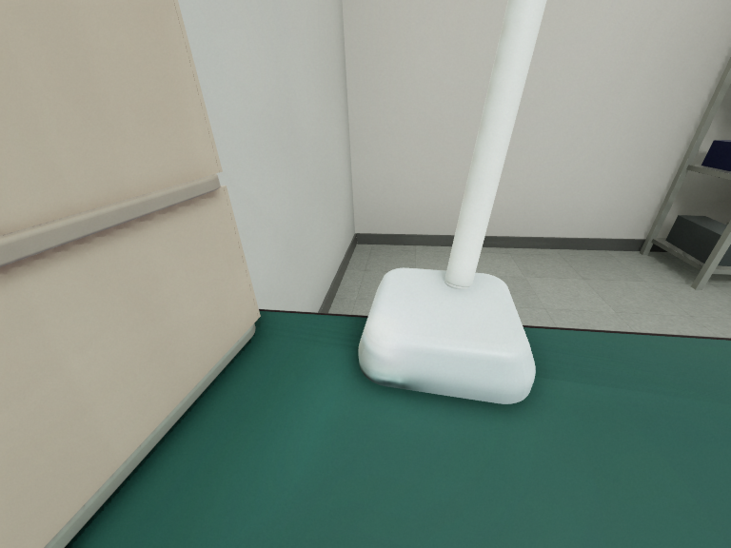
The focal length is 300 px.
1. Depth order question: does point (72, 362) come after point (524, 362) going away from the camera? Answer yes or no.
No
2. Report the depth difference of point (235, 42) with respect to point (655, 445).
52.8 centimetres
3. Between point (640, 417) and point (98, 251), which is at greater depth?
Point (640, 417)
4. please estimate depth for point (577, 467)
9.6 centimetres
